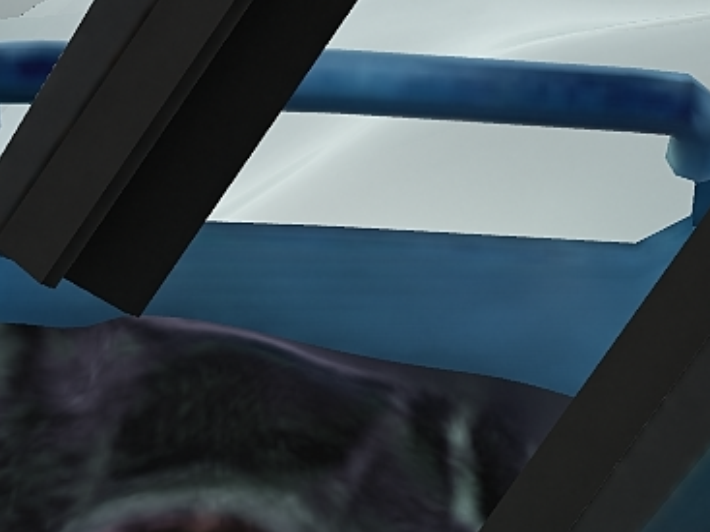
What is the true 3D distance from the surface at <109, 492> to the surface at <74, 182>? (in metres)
roughly 0.164 m
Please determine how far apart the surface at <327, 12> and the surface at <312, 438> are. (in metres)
roughly 0.161 m
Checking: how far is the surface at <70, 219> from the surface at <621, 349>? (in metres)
roughly 0.063 m
